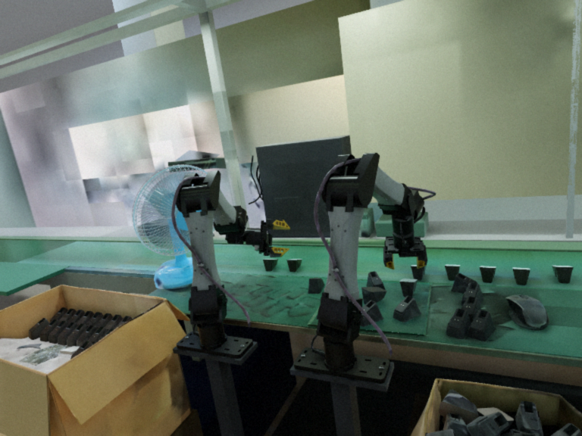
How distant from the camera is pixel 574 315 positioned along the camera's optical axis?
877 millimetres

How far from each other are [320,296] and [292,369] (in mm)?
352

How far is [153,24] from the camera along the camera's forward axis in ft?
5.83

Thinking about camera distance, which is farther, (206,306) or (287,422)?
(287,422)

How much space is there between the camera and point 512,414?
30.63 inches

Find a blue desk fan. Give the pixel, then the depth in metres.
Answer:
(174, 271), 1.414 metres

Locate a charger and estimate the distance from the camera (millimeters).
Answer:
[456, 400], 738 millimeters

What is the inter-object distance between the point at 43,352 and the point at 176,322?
37.7cm

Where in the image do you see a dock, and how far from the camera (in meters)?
(379, 293), 1.047 meters

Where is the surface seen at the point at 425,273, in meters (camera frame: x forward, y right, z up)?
(1.236, 0.437, -0.181)

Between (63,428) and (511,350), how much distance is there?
0.96m

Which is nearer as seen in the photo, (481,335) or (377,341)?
(481,335)

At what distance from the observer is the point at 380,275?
4.177ft

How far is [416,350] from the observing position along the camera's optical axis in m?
2.03

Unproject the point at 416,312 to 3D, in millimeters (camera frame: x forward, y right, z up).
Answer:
(965, 318, -239)

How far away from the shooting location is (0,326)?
3.755 feet

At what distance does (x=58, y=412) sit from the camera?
2.636ft

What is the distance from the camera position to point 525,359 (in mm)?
786

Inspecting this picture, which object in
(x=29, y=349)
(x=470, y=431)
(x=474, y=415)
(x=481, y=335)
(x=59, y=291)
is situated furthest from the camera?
(x=59, y=291)

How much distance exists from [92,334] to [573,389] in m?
1.88
